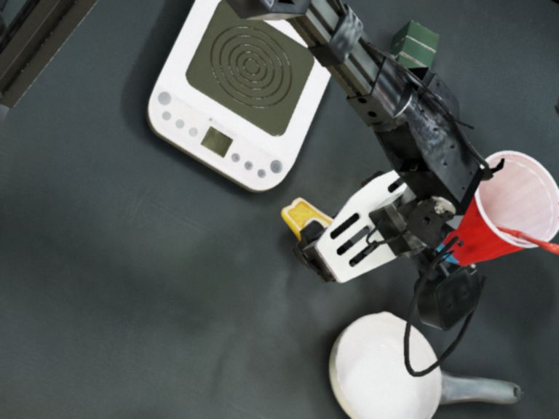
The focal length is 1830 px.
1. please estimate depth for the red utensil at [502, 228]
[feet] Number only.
5.7
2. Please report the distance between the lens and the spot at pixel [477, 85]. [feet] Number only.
6.3
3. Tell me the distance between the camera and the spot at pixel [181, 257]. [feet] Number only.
5.5
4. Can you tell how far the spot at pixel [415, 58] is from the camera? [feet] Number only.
6.1
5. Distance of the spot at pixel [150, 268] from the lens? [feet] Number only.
5.5
